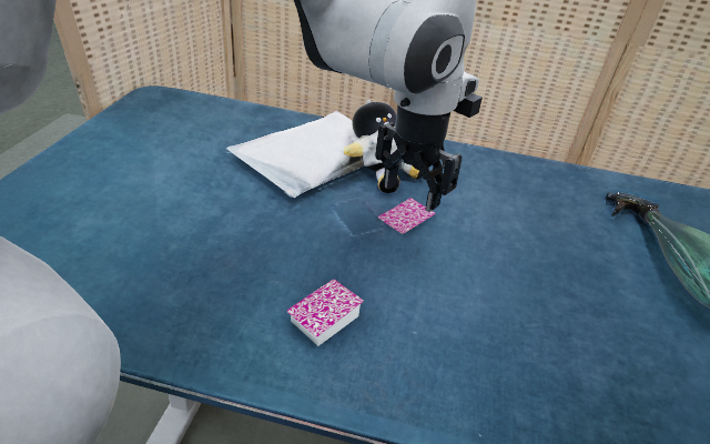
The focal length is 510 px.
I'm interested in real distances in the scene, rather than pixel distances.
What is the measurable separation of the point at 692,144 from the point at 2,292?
1441mm

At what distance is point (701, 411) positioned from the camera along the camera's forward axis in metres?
0.622

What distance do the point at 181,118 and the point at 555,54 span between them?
34.96 inches

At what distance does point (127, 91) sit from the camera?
114.9 centimetres

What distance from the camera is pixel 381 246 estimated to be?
0.808 meters

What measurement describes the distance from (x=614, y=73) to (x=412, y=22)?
2.944ft

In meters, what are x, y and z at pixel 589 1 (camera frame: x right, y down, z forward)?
(0.532, -0.500, 1.149)

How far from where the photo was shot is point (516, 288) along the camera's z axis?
76.2 centimetres

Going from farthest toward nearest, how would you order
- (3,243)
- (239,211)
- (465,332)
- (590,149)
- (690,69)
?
(590,149), (690,69), (239,211), (465,332), (3,243)

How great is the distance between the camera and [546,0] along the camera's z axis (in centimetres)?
116.8

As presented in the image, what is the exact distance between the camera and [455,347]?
664 millimetres

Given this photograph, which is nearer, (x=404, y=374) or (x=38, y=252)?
(x=404, y=374)

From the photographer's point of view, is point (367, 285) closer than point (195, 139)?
Yes

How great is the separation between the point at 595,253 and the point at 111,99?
3.377ft

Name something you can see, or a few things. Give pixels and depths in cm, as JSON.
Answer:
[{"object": "pink patterned box", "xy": [318, 304], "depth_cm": 66.6}, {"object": "pink patterned rectangle", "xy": [404, 223], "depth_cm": 85.5}, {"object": "green bottle", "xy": [693, 273], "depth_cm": 74.1}]

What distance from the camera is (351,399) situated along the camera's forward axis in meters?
0.592

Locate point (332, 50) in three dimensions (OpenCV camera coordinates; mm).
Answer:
(-26, -198, 584)

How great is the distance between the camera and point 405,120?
69.5 cm
